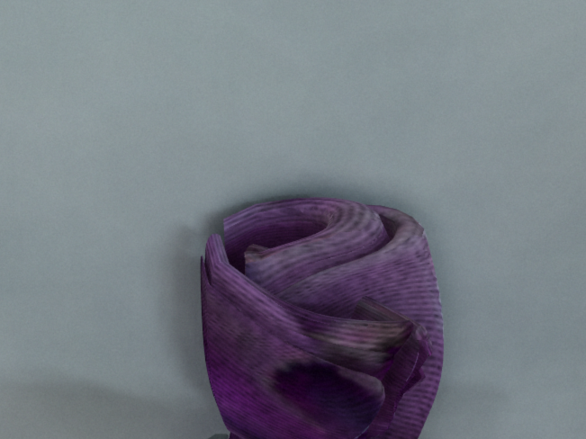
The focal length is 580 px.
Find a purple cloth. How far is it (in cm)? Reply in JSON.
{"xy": [301, 372], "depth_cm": 10.2}
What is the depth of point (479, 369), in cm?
16.4
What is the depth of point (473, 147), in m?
0.121
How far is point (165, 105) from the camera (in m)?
0.115
